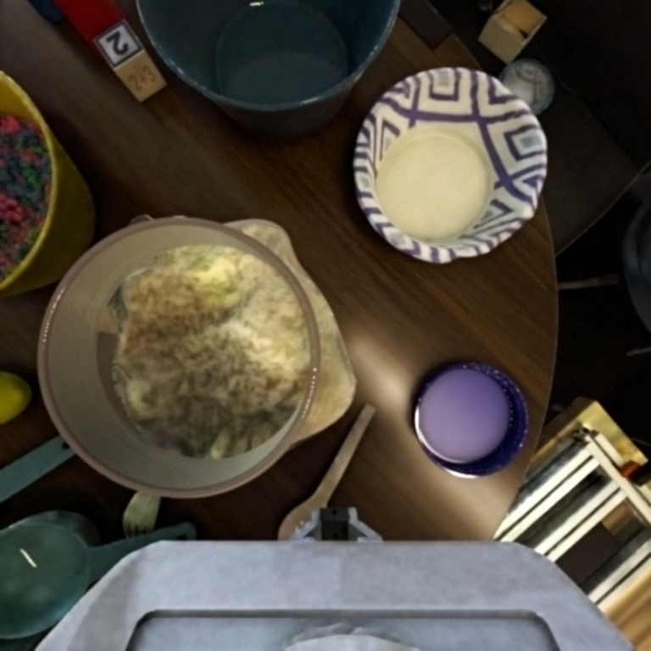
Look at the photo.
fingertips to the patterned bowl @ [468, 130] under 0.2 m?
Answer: no
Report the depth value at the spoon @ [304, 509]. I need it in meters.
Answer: 0.227
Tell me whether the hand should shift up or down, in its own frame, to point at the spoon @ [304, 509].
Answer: down
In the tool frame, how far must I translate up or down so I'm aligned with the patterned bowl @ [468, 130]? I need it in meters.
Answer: up by 0.307
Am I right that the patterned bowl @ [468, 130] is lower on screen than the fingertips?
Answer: no
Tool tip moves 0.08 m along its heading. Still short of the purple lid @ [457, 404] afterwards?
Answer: no
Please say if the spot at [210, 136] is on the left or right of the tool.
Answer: left
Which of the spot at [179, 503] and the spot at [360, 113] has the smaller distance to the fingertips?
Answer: spot at [179, 503]
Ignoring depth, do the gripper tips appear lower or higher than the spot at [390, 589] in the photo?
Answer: higher
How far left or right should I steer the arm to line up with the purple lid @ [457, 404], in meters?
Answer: right by 0.112
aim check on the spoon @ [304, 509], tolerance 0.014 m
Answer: no
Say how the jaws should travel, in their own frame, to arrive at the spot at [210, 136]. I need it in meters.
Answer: left by 0.110, up by 0.309, forward by 0.016
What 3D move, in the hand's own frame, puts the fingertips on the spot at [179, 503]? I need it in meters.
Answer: left by 0.137, down by 0.020, forward by 0.055
